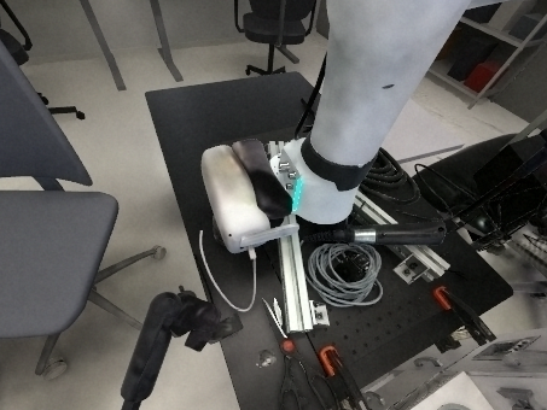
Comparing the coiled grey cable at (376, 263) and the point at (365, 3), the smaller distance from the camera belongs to the point at (365, 3).
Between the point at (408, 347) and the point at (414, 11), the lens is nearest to the point at (414, 11).
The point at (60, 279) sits 23.0 inches from the camera.
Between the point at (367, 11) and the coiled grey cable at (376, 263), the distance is 15.2 inches.
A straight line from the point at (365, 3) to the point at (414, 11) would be 1.3 inches long.
